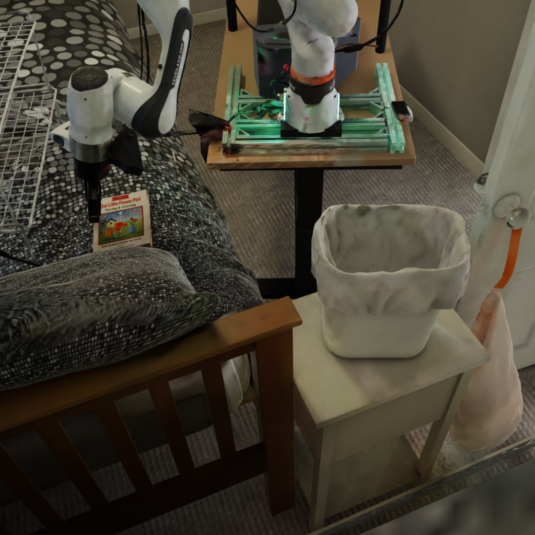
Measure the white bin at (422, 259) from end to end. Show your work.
Actual size ≈ 26.1 cm
Endpoints: (316, 281), (467, 281)
Size in the image = 467 − 316 = 151 px
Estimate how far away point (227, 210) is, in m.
2.57
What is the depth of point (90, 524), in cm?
132.7
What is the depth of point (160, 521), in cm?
170.6
